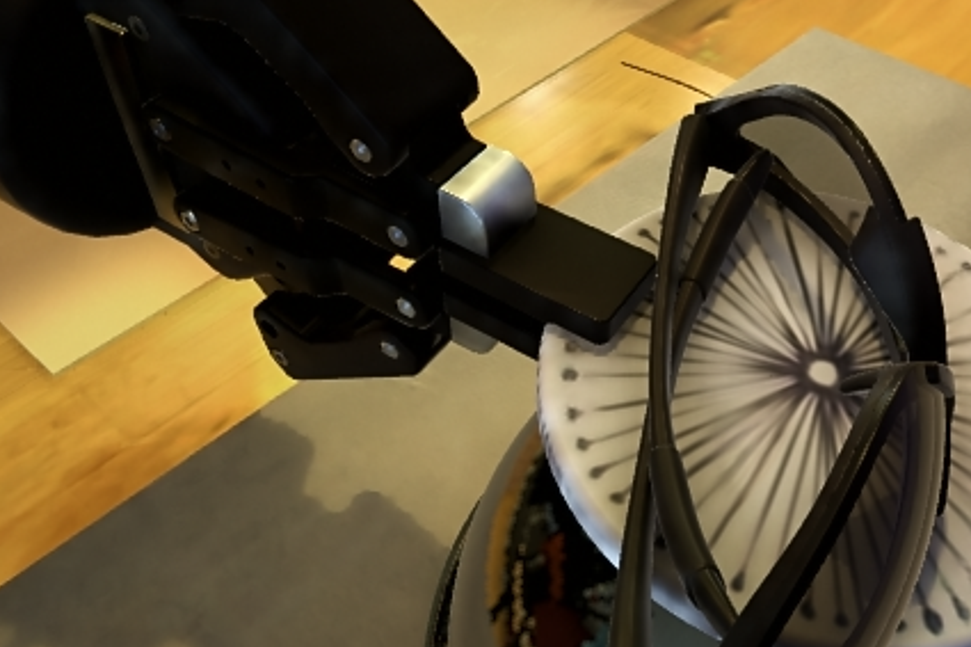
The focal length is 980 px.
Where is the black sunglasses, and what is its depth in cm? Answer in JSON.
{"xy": [814, 590], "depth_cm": 11.6}
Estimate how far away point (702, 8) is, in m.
2.07
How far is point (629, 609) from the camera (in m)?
0.13
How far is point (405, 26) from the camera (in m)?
0.18
